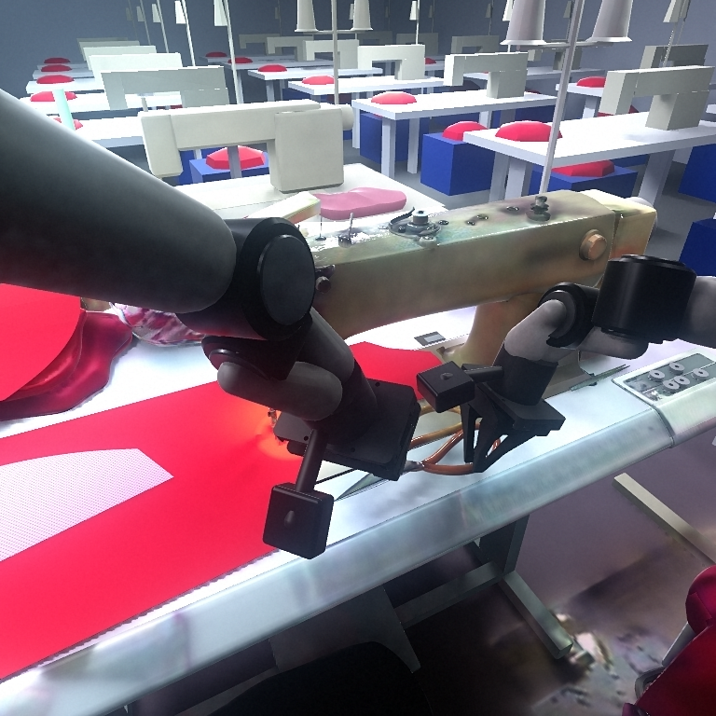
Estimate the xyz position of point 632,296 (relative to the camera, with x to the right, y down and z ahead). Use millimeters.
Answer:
(208, -47, 385)

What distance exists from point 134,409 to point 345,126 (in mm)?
1161

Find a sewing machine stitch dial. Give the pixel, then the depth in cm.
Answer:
[593, 245], 63.7 cm

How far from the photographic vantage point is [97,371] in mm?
756

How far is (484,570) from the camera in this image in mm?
1277

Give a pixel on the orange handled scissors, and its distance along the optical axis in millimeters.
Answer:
[443, 450], 579 millimeters

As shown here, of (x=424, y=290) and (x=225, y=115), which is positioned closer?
(x=424, y=290)

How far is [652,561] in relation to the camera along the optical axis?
1360 millimetres

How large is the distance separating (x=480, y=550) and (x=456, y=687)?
334 mm

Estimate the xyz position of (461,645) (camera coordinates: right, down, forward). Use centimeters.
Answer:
(24.0, 66.9, 118.4)

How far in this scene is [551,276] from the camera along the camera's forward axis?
652 millimetres

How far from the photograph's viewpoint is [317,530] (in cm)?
34.2

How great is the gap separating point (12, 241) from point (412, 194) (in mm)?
1469

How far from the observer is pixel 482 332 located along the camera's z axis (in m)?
0.74

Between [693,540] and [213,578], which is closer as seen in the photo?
[213,578]

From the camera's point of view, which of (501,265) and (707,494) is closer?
(501,265)

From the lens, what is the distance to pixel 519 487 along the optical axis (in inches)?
23.41

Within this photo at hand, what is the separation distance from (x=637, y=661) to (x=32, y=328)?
139.4 cm

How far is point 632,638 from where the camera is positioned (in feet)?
3.92
